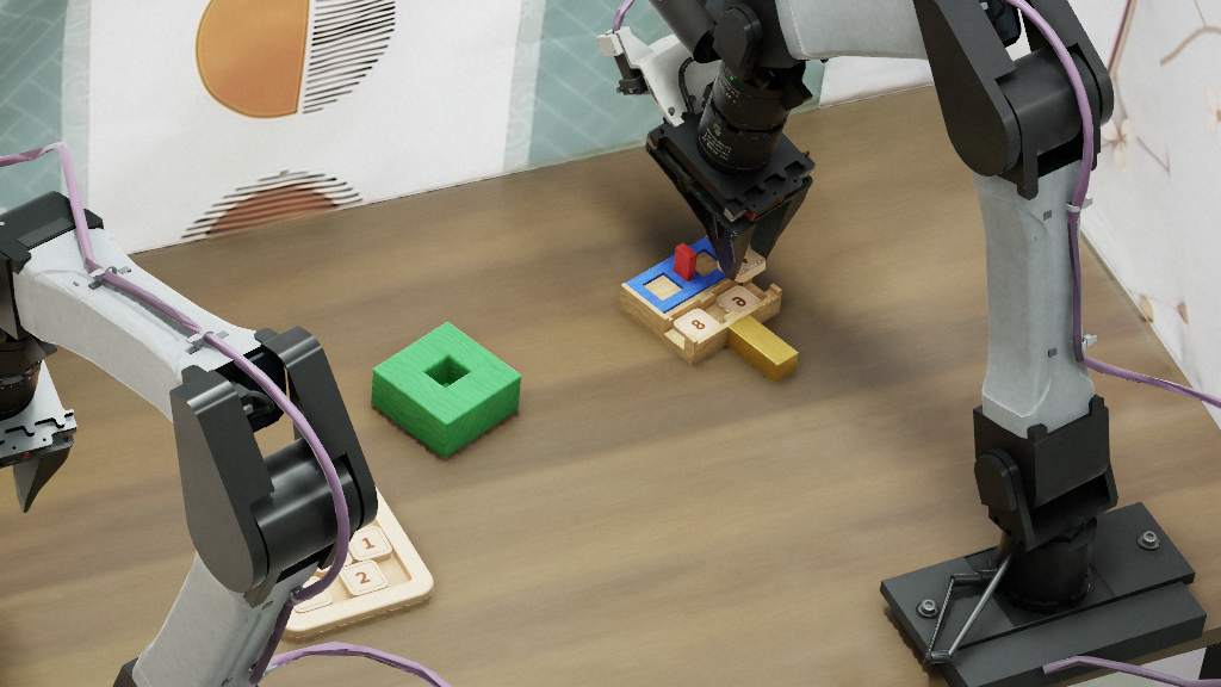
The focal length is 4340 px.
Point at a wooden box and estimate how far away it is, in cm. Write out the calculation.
Pixel: (645, 299)
Opposite edges: (652, 267), (796, 368)
Span in the image = √((796 − 652)² + (368 − 267)²) = 176 px
Actual span ≈ 13.5 cm
Distance from the camera = focal length × actual span ÷ span in the image = 4340 × 13.5 ÷ 176 = 332.9 cm
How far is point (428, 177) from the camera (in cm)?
325.4
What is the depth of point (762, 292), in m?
3.190
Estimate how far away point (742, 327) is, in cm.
314.6
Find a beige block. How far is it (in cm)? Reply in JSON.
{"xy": [358, 585], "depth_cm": 293.6}
